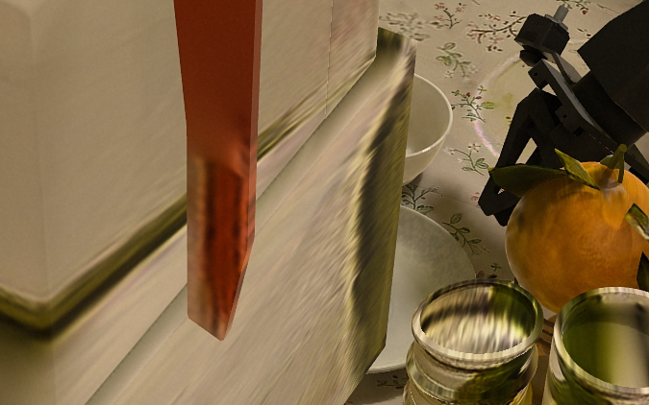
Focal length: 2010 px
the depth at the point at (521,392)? 115.8 cm
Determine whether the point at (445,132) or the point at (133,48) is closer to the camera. the point at (133,48)
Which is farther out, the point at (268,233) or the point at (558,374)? the point at (558,374)
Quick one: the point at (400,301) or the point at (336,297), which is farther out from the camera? the point at (400,301)
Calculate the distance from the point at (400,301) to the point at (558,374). 29.1 cm
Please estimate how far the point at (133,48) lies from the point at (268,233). 20.5 cm
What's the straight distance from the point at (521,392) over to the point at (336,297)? 14.4 cm
